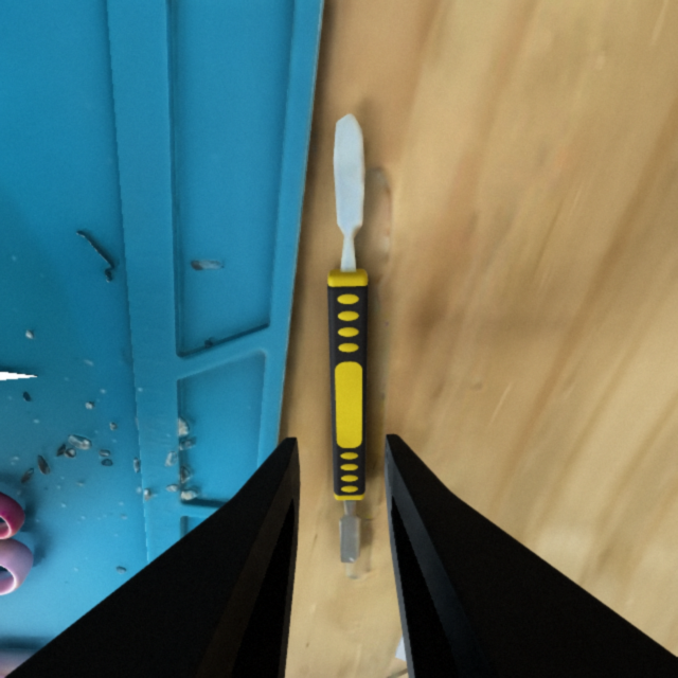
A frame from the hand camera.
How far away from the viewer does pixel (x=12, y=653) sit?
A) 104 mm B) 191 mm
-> B
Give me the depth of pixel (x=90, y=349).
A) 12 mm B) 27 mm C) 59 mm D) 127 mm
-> D
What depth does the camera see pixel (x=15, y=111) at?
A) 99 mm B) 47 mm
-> A
